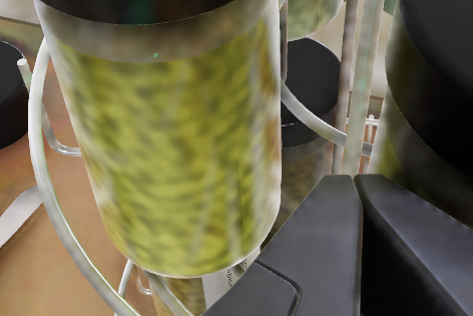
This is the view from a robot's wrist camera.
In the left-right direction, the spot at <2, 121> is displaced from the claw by 13.9 centimeters to the left.
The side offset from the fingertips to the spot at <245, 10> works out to 1.5 centimeters to the left.
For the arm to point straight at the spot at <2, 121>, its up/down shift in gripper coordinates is 8.4 centimeters down.
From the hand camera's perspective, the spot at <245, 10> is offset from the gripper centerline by 2.5 centimeters up.
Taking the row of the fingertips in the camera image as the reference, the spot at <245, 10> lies above it.
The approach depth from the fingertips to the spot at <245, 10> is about 2.1 centimeters.
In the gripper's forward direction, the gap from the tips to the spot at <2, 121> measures 24.4 centimeters.
